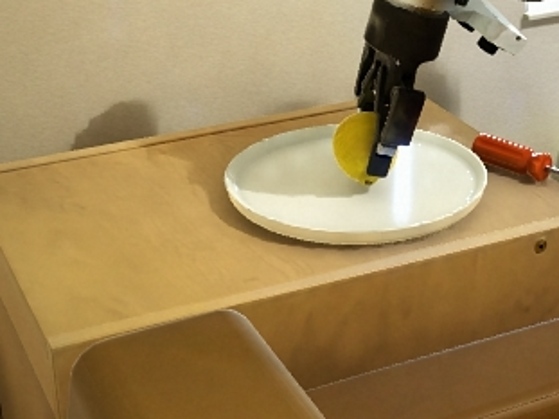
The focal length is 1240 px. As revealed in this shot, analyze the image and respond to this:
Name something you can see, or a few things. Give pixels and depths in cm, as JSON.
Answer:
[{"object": "yellow lemon", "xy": [353, 157], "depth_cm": 121.0}, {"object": "red screwdriver", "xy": [522, 155], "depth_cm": 126.9}]

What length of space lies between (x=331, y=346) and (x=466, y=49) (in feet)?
2.172

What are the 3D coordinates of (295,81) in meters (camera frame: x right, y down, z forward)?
(0.021, -0.162, 1.567)

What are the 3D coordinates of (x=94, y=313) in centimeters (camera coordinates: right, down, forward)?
(-15.6, 8.8, 105.9)

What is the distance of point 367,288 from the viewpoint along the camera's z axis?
1108 mm

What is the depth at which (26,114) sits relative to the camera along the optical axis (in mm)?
1447

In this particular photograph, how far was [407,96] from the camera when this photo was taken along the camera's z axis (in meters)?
1.140

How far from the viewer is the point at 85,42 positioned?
1.440 metres

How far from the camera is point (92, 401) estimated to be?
2.456 feet

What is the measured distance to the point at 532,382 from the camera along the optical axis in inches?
39.66

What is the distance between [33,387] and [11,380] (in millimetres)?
151

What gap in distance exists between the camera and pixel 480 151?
51.22 inches

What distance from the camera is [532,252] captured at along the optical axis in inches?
46.04
